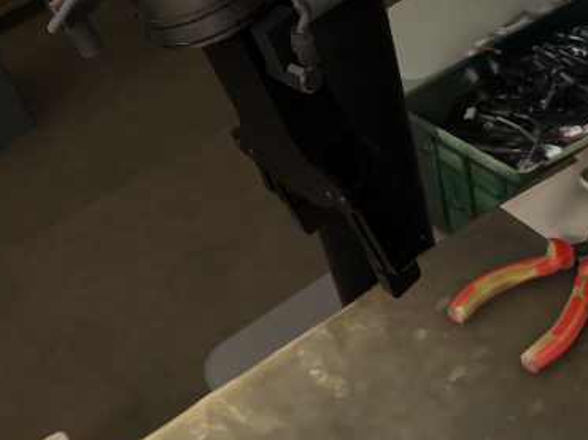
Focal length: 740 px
Check the photo: how much farther is the point at (488, 42) than the point at (380, 80)? [centimeters] Say it as you would aloud. One hundred two centimetres.
Judge whether the red handled pliers @ (577, 315) lies more than 100 centimetres away from the camera. Answer yes or no. No.
Estimate depth: the point at (498, 50). [centimeters] Say it as you would aloud. One hundred sixty-five centimetres.
